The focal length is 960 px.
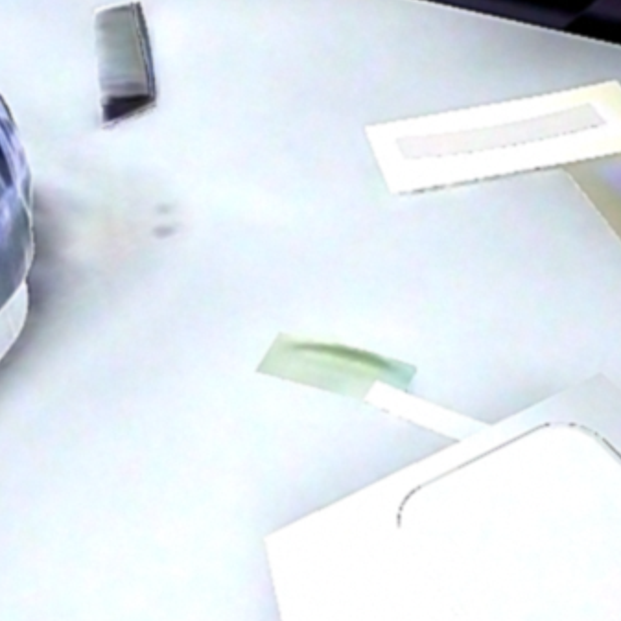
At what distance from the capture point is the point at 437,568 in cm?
17.3

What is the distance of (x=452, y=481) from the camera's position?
0.186 m

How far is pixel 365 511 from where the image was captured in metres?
0.183

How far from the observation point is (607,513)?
17.8cm

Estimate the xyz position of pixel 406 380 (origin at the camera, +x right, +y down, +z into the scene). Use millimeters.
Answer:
(26, 19, 262)

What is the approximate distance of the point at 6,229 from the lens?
0.269m

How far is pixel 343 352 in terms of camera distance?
0.887 feet

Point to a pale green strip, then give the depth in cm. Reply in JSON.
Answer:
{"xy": [334, 362], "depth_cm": 26.9}

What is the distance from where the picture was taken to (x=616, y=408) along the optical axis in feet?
0.641

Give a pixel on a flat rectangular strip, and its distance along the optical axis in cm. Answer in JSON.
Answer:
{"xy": [494, 139], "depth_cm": 33.9}

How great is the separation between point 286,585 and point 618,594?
5.7 centimetres

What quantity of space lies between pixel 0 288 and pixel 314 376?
0.092m

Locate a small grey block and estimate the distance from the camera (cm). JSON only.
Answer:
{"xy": [126, 100], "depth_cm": 38.3}

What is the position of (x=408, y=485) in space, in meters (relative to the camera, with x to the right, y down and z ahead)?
(0.019, 0.033, 0.187)

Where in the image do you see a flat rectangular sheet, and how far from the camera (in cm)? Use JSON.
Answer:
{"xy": [406, 172], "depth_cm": 33.1}

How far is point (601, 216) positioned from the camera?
305 mm
